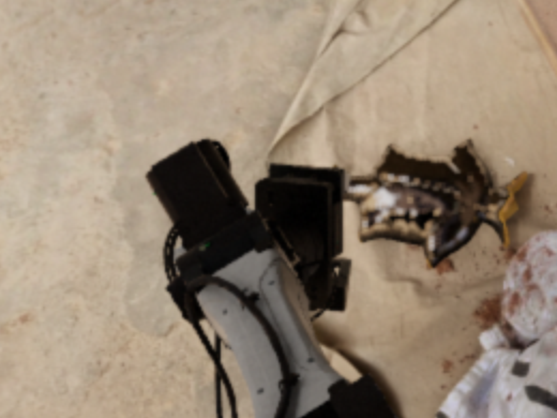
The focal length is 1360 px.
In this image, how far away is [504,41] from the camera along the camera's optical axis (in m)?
1.40

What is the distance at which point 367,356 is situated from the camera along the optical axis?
1.25m

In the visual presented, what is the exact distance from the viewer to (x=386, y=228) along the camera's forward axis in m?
1.32

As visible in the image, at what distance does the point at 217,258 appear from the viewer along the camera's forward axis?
0.93m

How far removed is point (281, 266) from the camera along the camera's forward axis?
2.932ft

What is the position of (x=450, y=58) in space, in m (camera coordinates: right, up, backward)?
(0.180, 0.157, -1.410)

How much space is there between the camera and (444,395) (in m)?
1.22

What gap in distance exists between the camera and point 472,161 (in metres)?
1.32

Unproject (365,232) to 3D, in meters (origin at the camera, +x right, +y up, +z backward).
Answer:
(0.084, -0.023, -1.324)

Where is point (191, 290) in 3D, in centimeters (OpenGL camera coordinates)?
(-5.7, -5.3, -91.2)

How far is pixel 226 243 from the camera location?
3.070ft

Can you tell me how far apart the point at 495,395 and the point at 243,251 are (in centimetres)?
33.7

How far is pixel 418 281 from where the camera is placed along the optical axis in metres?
1.29
